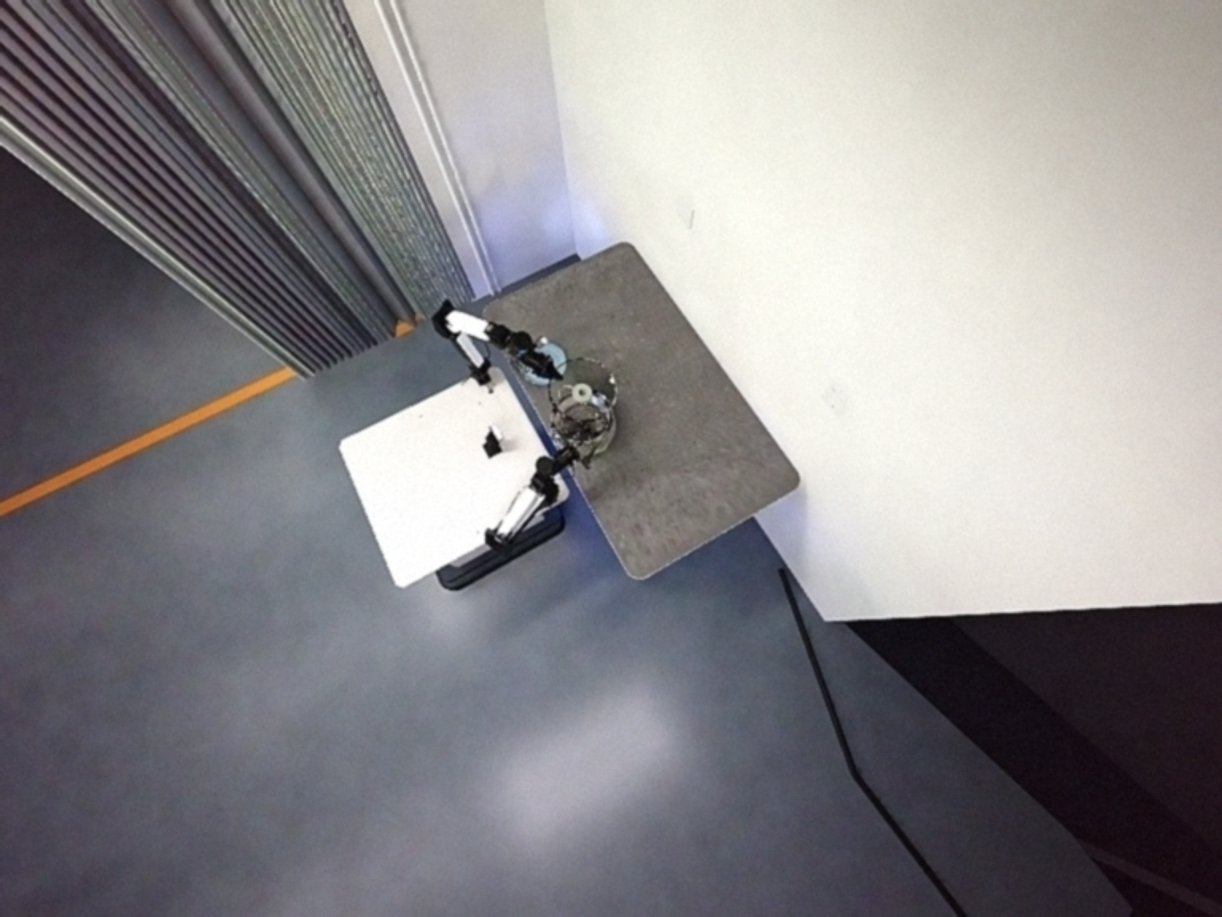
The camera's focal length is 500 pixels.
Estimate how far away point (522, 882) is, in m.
2.161
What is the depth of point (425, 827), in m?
2.238
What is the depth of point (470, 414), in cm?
206.0
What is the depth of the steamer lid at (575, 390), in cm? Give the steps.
Real span ≈ 23.9 cm
Edges: (547, 390), (616, 390)
Span in the image = 616 - 547 = 69 px
Distance = focal length * real span / span in the image = 500 * 23.9 / 69 = 173.2 cm
